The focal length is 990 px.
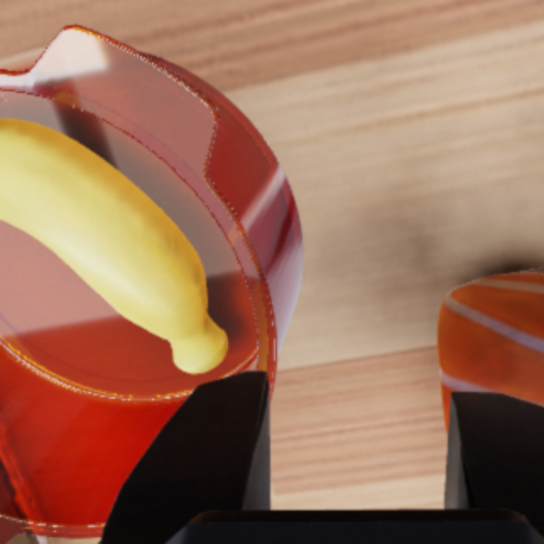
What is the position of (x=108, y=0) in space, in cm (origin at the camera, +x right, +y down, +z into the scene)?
(-3.0, -5.0, 18.4)

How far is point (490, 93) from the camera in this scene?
17.4 cm

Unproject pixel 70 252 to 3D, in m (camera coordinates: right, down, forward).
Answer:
(-0.036, -0.004, 0.183)

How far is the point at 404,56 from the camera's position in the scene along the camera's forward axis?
0.574ft

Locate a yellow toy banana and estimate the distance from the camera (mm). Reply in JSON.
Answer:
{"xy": [156, 291], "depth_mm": 184}

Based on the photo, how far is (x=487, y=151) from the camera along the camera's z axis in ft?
0.585

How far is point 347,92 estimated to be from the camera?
0.180 meters

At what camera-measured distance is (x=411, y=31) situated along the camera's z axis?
0.173m

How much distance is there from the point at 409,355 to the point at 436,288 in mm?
16

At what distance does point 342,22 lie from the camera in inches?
6.89

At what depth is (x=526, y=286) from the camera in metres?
0.175

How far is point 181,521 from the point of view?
109mm
